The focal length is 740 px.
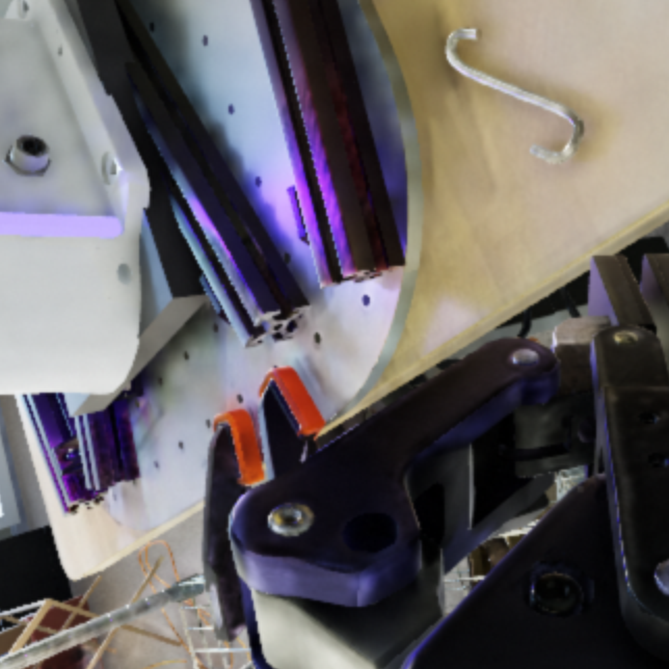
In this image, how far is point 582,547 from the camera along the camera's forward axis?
0.085m

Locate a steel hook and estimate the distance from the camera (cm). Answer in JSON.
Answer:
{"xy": [507, 88], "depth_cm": 23.3}

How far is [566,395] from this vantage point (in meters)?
0.116

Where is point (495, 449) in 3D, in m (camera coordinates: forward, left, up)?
(0.124, -0.028, -0.019)

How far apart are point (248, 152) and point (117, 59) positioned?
0.298ft

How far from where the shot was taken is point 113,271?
0.374 m

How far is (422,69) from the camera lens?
0.888 feet

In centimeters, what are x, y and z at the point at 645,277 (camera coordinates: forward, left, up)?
(15.5, -7.1, 1.3)

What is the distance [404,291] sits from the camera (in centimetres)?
29.1

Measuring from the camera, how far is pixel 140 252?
376 millimetres

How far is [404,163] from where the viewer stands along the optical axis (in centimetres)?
27.5

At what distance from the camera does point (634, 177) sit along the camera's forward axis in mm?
206

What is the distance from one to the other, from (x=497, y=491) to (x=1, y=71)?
363 millimetres

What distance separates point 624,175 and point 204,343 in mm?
269
